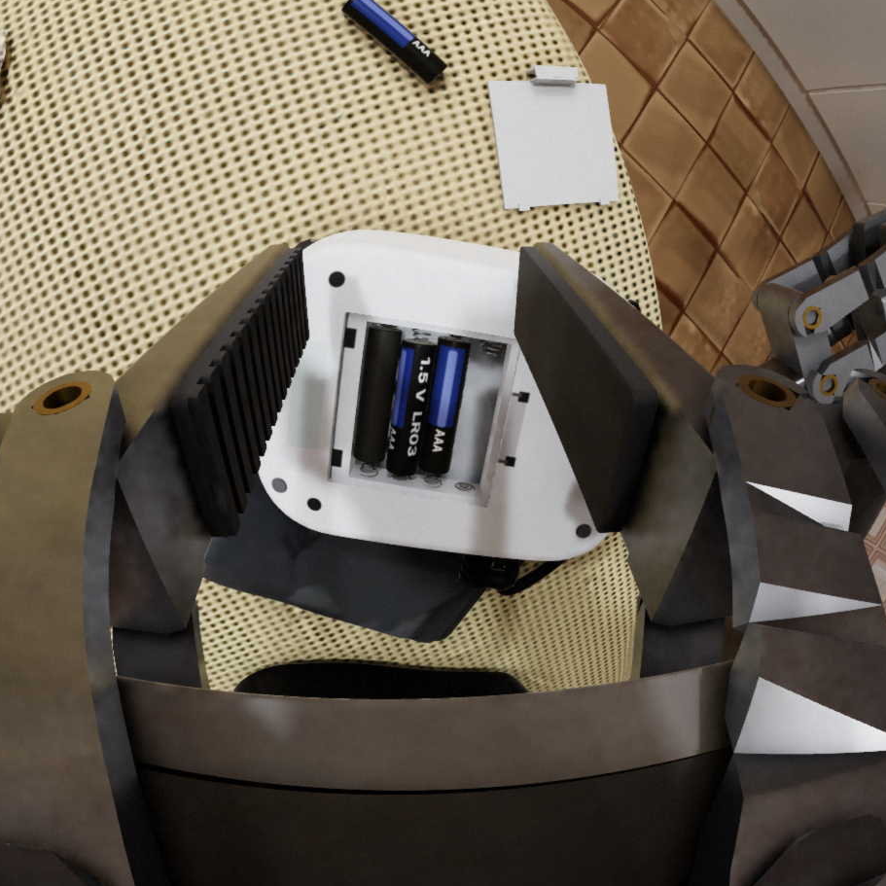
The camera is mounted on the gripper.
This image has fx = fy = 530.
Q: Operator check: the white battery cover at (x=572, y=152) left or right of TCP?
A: Right
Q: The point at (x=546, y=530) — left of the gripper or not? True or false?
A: False
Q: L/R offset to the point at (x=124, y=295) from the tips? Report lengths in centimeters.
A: Left 10.3 centimeters
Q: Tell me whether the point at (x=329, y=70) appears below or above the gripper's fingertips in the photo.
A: Above
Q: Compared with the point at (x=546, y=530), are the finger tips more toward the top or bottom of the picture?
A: Top
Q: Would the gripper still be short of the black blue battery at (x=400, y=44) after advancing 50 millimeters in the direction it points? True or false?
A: True
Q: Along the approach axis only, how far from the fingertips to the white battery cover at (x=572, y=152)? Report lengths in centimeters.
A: 10.6 centimeters
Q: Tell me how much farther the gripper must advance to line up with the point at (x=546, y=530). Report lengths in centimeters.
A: 1.3 centimeters
